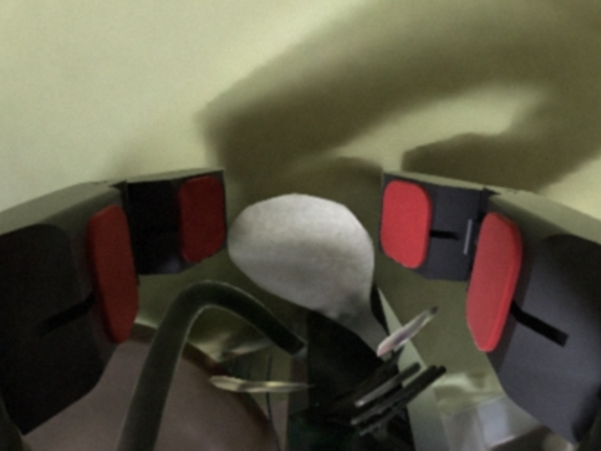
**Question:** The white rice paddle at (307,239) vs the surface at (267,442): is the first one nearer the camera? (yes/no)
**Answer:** yes

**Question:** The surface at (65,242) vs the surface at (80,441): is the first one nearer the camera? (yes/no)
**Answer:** yes

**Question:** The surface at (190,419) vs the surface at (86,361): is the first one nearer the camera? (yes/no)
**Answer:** no

